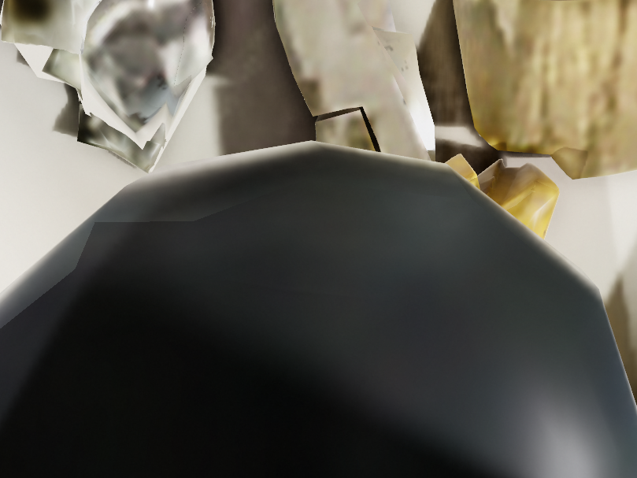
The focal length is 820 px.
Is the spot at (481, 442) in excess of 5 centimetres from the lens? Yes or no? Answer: Yes.
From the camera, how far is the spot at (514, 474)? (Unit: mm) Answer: 66 millimetres.
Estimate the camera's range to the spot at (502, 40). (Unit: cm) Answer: 17.5 centimetres.
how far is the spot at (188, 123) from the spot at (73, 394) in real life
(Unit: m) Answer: 0.132 metres.
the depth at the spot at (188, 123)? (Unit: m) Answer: 0.190 metres.
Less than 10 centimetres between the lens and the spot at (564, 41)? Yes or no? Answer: No.
